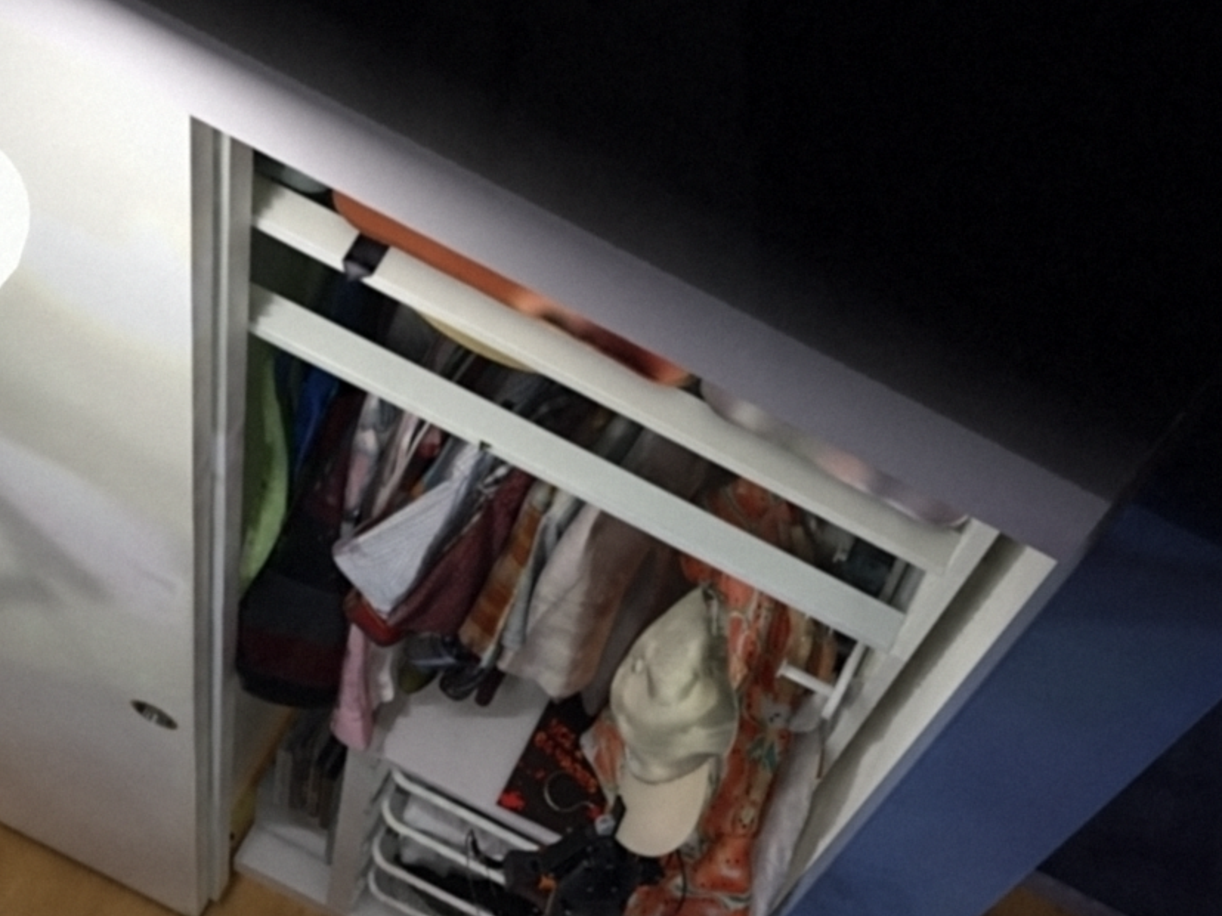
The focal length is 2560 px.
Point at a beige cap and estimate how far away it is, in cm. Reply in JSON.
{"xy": [676, 752], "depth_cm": 233.6}
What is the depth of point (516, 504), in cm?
258.9
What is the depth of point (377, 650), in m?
3.02
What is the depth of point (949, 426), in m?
1.60
